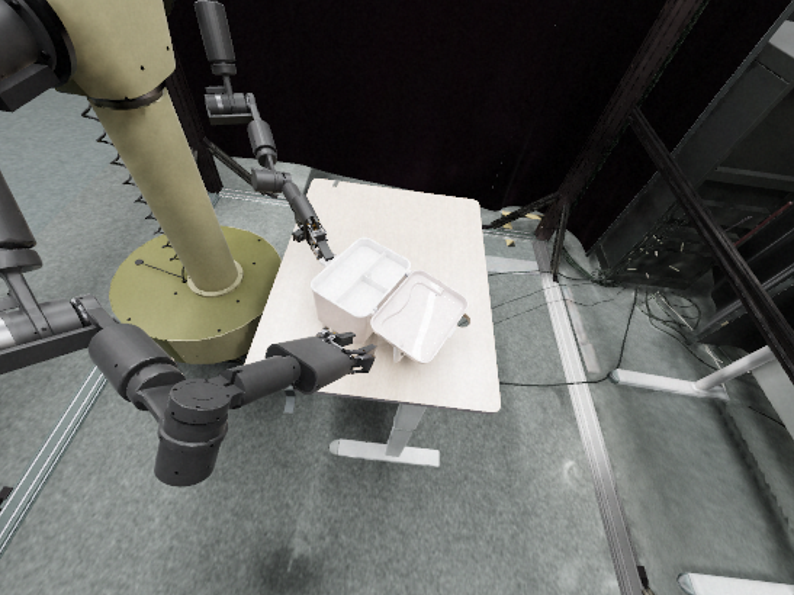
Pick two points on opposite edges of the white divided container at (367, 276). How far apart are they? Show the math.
True span ~ 15.4 cm
Opposite edges: (339, 255), (384, 296)
Span in the image = sqrt((384 - 339)**2 + (296 - 255)**2) = 61 px
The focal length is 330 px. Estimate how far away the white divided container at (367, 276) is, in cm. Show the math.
Depth = focal length * true span / span in the image = 330 * 15.4 / 61 = 83.3 cm
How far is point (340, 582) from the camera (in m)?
1.059
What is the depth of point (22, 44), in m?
0.491
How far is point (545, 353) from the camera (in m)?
1.618
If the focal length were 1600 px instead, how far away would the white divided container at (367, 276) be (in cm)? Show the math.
Depth = focal length * true span / span in the image = 1600 * 15.4 / 61 = 403.9 cm
